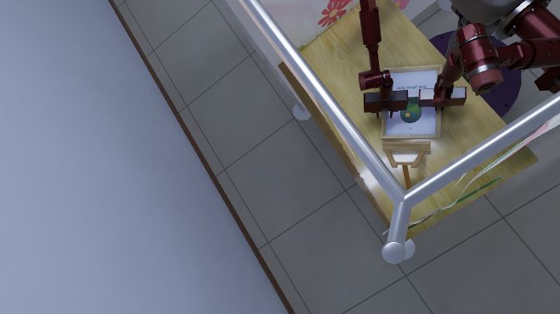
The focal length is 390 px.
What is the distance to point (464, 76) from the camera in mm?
1849

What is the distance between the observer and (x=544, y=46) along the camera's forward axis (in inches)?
40.64

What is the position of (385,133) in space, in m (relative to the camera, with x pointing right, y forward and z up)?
(0.444, 1.715, 0.097)

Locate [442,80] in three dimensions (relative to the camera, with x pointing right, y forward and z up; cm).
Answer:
(51.8, 131.9, 24.5)

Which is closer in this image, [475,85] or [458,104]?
[475,85]

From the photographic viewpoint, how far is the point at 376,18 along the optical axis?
129.3cm

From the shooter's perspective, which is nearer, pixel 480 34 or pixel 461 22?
pixel 480 34

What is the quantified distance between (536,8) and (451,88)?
0.299m

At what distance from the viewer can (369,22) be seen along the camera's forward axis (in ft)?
4.239

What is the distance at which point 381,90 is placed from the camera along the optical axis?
146.3 centimetres

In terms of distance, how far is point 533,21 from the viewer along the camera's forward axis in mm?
1200

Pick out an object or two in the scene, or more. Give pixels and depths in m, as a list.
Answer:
- light wooden easel stand (420, 147): 1.622 m

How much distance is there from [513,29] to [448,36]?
0.965 meters

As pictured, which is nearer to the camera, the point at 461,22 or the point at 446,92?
the point at 446,92

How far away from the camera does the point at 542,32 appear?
46.77 inches

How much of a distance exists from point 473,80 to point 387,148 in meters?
0.677

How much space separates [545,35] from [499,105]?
0.903m

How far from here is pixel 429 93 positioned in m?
1.531
